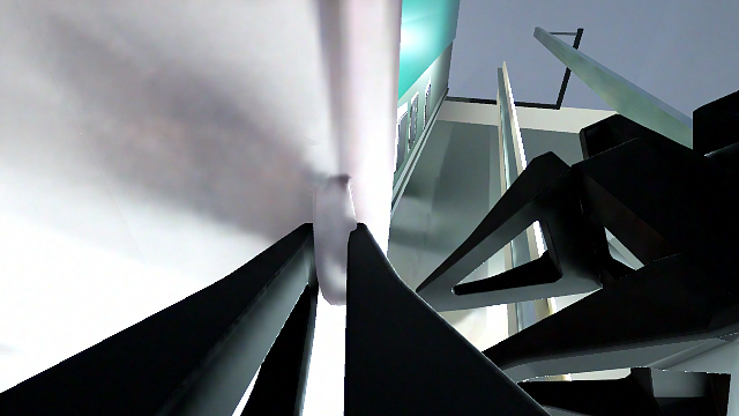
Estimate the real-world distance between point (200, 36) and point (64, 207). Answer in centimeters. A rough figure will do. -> 7 cm.
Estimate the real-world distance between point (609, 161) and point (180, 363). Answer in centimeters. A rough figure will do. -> 13 cm.
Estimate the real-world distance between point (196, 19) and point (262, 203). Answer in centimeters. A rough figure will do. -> 4 cm.
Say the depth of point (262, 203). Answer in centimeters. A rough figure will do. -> 8 cm.
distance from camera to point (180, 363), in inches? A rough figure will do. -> 1 in.
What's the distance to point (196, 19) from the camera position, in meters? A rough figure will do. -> 0.06 m.
